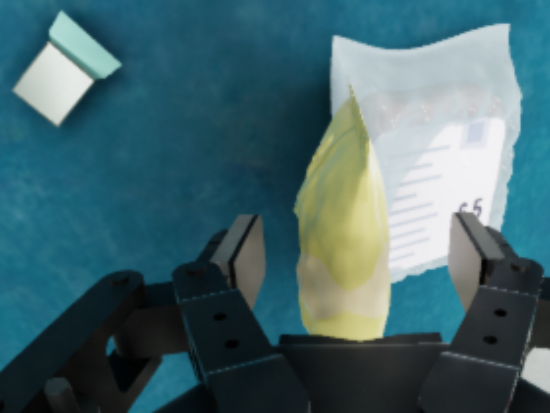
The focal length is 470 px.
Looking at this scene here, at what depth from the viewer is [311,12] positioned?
0.176 m

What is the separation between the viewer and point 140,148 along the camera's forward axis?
7.33 inches

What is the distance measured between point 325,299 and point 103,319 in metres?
0.066

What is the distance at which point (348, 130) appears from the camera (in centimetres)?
14.3

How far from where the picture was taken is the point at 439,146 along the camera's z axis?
0.182 m

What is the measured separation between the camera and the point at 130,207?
0.650ft

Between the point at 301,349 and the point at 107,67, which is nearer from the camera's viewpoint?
the point at 301,349

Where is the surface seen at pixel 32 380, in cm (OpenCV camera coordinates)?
(-4.5, 3.1, 7.5)

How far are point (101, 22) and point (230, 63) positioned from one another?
5.3cm

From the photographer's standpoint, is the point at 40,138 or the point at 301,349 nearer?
the point at 301,349

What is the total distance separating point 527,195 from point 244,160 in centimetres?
18.3

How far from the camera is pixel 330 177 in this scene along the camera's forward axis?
132 mm

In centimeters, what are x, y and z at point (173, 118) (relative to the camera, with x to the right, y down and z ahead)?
(-4.1, -3.4, 18.4)

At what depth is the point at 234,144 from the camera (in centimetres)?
19.7

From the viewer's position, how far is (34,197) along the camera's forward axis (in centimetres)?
18.3

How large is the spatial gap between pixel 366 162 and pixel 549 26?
17.4 centimetres

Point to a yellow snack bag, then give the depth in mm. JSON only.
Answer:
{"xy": [332, 238], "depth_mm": 126}

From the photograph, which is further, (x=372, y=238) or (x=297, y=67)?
(x=297, y=67)
